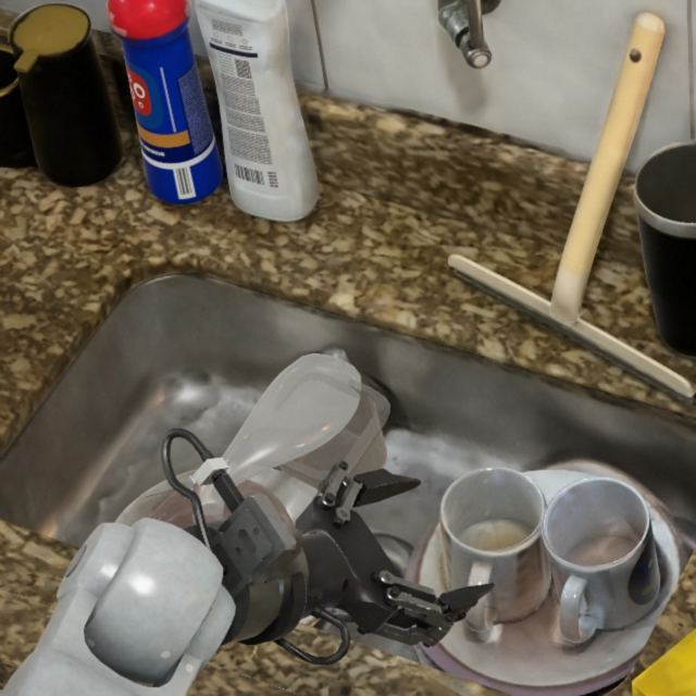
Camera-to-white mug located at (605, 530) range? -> 2.20 m.
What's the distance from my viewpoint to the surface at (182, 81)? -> 2.27 m.
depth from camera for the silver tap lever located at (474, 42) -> 2.08 m.
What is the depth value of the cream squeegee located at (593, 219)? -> 2.13 m.
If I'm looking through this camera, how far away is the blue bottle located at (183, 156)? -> 2.32 m.
